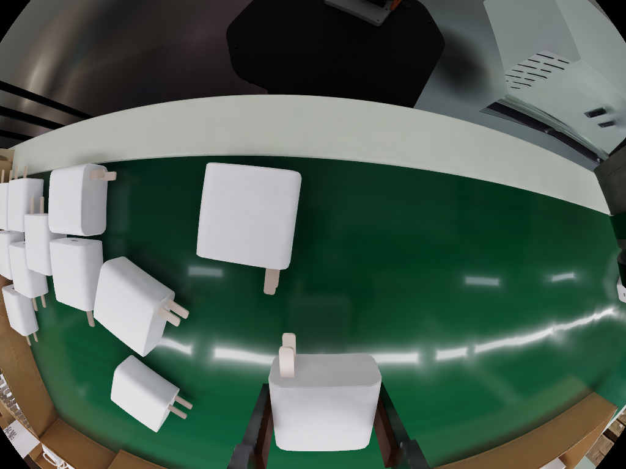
[request] quick q: pixel (26, 252) farther from cam than the white charger seen at (323, 385)?
[reply] Yep.
[request] Let me know the depth of pixel (88, 231). Spell it out.
[reply] One hundred twenty-eight millimetres.
[request] From the camera, how far is pixel (38, 228)? Spell it out.
[reply] One hundred nineteen millimetres.
[request] Calculate the distance from pixel (343, 46) to pixel (101, 215). Spell it out.
[reply] Six hundred nine millimetres.
